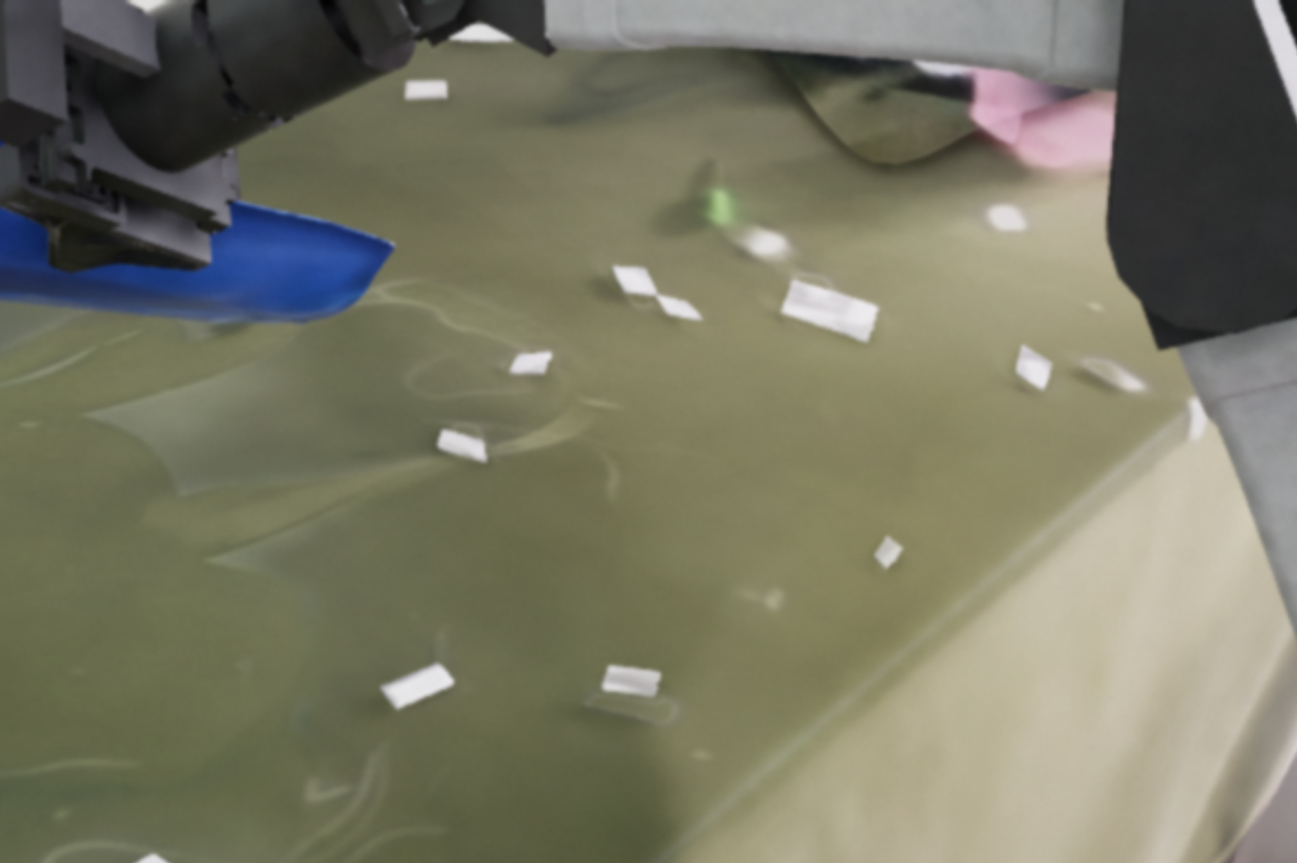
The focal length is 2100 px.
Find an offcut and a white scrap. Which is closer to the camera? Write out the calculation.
Offcut: at (810, 305), depth ≈ 116.2 cm
White scrap: at (423, 683), depth ≈ 86.1 cm
Comparison: 86.1 < 116.2
Closer: white scrap
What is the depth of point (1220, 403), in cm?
63.6
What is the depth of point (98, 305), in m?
0.936
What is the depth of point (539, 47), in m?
0.665
